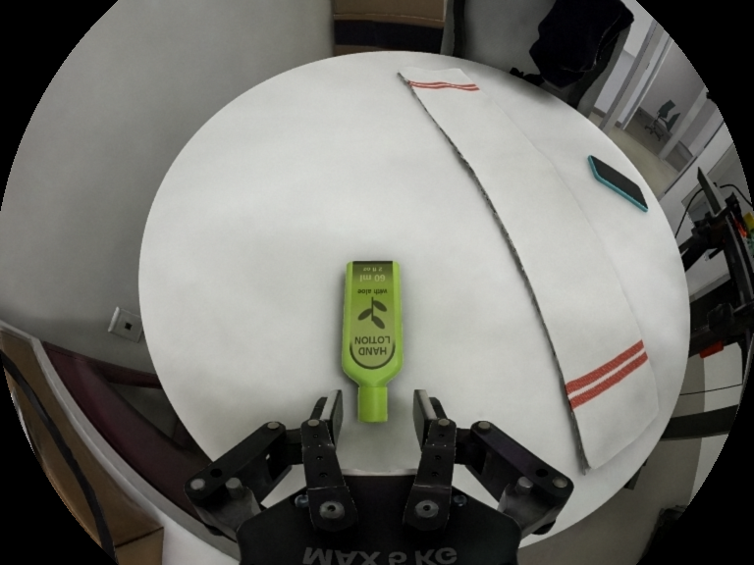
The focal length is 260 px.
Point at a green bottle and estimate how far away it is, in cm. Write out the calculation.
Location: (365, 333)
Edge pixels: (372, 260), (372, 386)
Size in pixels = 386 − 260 = 126 px
Physical size ≈ 9.2 cm
Depth = focal length × physical size ÷ size in pixels = 260 × 9.2 ÷ 126 = 19.0 cm
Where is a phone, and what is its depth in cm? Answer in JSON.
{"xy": [632, 190], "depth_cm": 29.0}
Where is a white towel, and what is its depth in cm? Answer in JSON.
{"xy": [571, 320], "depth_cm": 19.8}
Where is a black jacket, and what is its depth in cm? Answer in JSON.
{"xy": [562, 68], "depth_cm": 31.7}
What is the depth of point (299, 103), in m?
0.350
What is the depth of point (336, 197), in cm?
25.5
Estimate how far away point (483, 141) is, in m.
0.304
